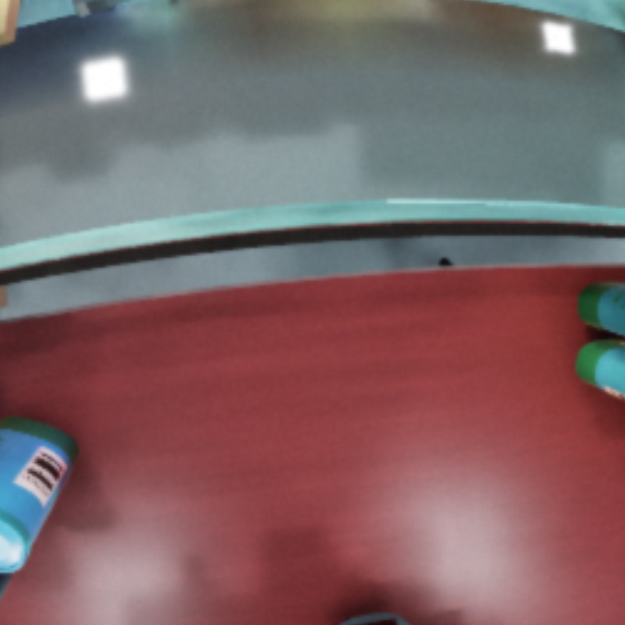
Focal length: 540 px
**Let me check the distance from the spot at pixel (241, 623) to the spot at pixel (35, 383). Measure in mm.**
~148 mm

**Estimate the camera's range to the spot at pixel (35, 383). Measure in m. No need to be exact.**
~0.20 m

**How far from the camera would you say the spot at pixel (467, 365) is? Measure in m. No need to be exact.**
~0.23 m

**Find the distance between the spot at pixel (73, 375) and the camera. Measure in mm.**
~199 mm

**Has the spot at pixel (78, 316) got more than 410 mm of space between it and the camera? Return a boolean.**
false

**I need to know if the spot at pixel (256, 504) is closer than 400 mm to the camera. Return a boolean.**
true

